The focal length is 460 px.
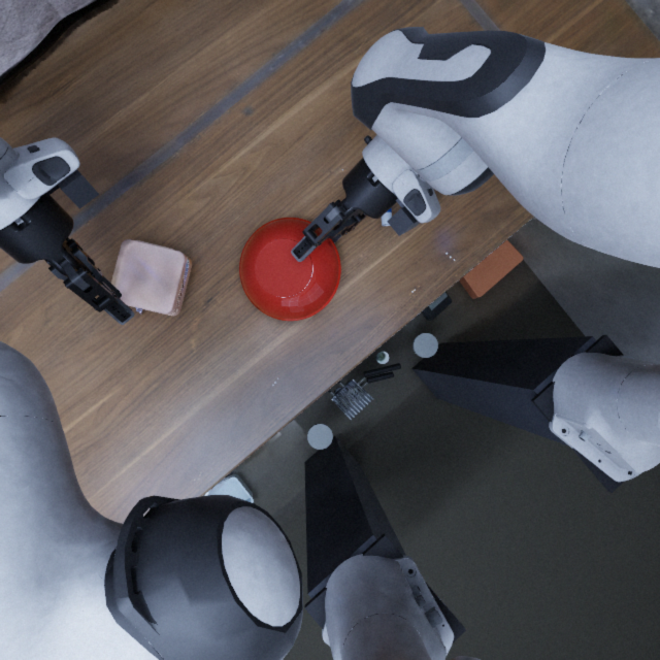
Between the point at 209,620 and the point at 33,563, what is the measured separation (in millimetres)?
86

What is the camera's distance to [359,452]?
1.615 meters

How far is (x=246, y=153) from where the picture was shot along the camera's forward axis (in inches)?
29.93

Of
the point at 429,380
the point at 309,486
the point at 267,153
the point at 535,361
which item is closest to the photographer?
the point at 267,153

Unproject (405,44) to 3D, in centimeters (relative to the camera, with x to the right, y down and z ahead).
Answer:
(6.8, -25.5, 41.0)

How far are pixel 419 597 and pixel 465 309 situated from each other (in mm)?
1143

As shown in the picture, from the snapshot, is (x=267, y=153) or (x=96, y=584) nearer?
(x=96, y=584)

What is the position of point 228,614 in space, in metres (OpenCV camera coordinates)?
(-0.050, 0.139, 0.225)

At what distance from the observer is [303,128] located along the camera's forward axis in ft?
2.519

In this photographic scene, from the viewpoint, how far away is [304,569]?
1.587 m

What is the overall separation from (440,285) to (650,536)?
61.49 inches

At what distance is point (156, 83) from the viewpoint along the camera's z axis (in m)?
0.756

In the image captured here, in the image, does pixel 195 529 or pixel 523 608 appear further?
pixel 523 608

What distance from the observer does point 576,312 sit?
1624 mm

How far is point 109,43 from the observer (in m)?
0.754

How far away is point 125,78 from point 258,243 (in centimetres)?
36.7

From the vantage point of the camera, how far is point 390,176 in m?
0.578
